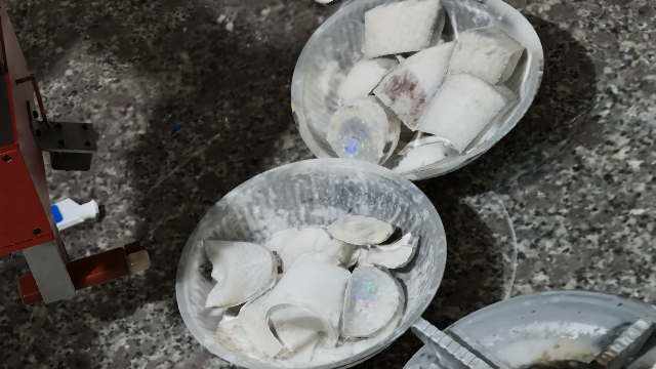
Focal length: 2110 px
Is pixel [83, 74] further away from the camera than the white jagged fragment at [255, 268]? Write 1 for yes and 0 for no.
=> 1
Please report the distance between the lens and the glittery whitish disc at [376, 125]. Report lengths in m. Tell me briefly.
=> It's 1.39 m away.
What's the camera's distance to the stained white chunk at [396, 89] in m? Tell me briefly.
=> Maybe 1.42 m.
